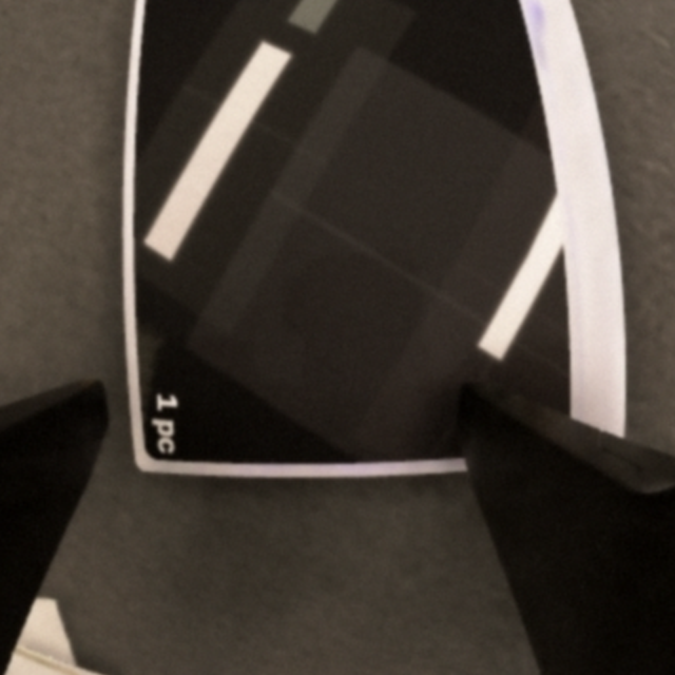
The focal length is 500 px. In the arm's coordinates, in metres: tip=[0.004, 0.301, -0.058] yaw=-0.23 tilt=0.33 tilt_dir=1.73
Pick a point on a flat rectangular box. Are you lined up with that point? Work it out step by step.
Flat rectangular box: at (423, 223)
Going straight down, the gripper lands at: (288, 401)
Offset right in the image ≈ 0.030 m
Offset up in the image ≈ 0.039 m
Image right, in the arm's axes = (cos(yaw), sin(yaw)) = (cos(-0.23), sin(-0.23)) = (0.974, -0.228)
Image up, in the arm's axes = (-sin(yaw), cos(yaw)) = (0.228, 0.974)
Move = offset right * image right + offset up * image up = 0.030 * (0.974, -0.228) + 0.039 * (0.228, 0.974) = (0.038, 0.031) m
New position = tip + move = (0.004, 0.301) + (0.038, 0.031) = (0.042, 0.332) m
Length of the move = sqrt(0.038^2 + 0.031^2) = 0.049 m
Lined up (within 0.02 m)? 0.049 >= 0.02, so no
